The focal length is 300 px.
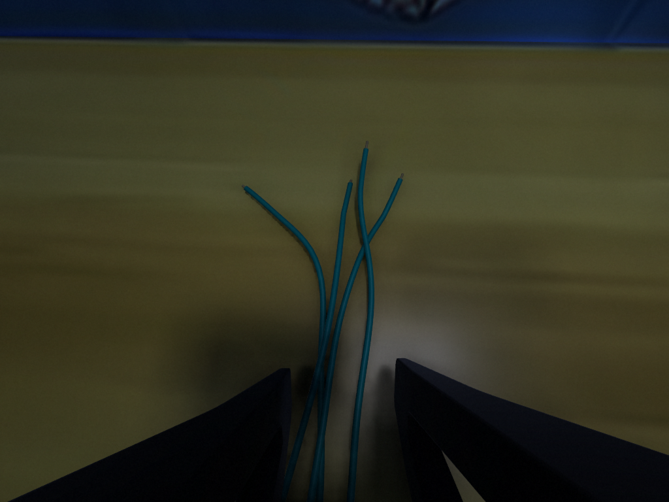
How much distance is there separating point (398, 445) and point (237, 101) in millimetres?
159

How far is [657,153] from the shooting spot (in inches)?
5.12

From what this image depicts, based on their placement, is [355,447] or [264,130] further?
[264,130]

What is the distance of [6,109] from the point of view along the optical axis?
0.154 meters

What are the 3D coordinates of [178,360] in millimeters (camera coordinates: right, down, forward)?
(-50, 35, 98)

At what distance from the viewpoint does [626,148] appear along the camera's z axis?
0.132 meters

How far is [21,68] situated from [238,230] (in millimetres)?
171

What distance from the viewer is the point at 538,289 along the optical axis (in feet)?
0.345

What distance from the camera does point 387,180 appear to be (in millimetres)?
127

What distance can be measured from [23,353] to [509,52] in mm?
248

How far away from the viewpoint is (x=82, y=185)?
0.131m

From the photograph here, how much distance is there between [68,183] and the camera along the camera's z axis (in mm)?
131

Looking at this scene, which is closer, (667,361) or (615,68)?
(667,361)

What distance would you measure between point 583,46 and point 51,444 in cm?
28.3

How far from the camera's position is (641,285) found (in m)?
0.105

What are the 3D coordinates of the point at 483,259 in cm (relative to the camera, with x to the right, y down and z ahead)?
(5.4, 0.3, 11.1)
